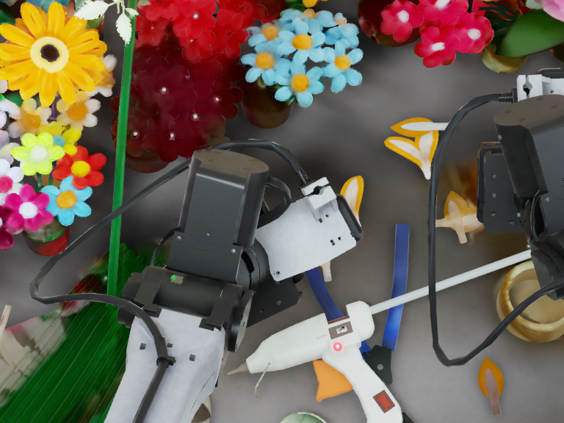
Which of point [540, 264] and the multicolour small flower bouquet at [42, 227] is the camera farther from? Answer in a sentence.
Of point [540, 264] and the multicolour small flower bouquet at [42, 227], the camera is farther from the multicolour small flower bouquet at [42, 227].
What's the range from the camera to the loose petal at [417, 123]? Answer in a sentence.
The range from the camera to the loose petal at [417, 123] is 1.77 m.
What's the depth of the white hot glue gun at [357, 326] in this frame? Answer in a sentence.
Along the camera's viewing axis, the white hot glue gun at [357, 326] is 1.68 m out.
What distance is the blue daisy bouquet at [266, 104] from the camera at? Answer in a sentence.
The scene depth at the blue daisy bouquet at [266, 104] is 1.74 m.
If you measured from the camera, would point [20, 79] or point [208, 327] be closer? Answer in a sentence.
When point [20, 79] and point [208, 327] are compared by distance to the camera, the closer is point [208, 327].
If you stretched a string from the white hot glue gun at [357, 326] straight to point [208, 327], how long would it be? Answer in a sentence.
Going straight from the white hot glue gun at [357, 326] to point [208, 327] covers 0.36 m.
